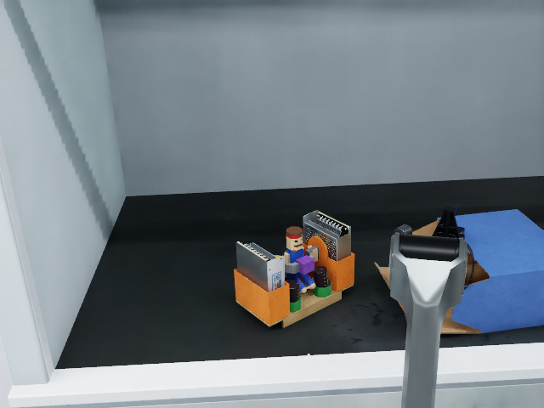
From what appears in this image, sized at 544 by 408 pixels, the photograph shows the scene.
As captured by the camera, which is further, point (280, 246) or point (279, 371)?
point (280, 246)

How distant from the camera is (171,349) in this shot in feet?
3.75

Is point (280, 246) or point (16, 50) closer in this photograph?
point (16, 50)

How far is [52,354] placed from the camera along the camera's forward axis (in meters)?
1.10

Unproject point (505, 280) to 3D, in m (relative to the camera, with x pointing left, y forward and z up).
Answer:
(-0.411, 1.109, -0.135)

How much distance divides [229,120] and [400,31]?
0.50m

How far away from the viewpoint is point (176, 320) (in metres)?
1.23

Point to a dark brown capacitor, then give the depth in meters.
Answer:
(317, 274), 1.225 meters

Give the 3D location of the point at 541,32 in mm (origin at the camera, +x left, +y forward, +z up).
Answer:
(-698, 1630, 443)

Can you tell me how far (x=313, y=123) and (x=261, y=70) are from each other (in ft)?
0.66

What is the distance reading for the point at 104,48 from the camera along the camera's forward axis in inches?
62.93

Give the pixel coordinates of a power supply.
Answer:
[253,260]

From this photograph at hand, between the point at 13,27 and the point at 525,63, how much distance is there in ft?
4.17

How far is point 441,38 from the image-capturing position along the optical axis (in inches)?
64.00

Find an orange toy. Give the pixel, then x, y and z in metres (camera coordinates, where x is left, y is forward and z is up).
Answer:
(248, 293), at (0.044, 1.192, -0.170)

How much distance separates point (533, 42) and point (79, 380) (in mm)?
1362

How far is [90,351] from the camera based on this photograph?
1148mm

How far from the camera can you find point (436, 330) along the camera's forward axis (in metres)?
0.77

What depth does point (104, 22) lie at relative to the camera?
5.167 feet

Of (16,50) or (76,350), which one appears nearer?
(16,50)
